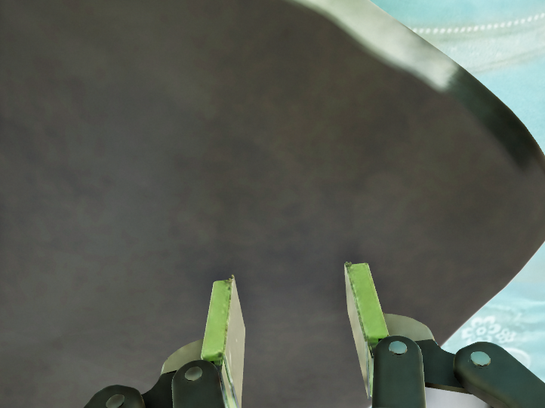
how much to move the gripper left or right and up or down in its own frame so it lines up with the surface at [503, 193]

right: 8 cm, then up: 3 cm

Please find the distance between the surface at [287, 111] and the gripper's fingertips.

6 cm

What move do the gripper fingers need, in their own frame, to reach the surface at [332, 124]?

right: 1 cm, then up: 6 cm, then forward: 2 cm

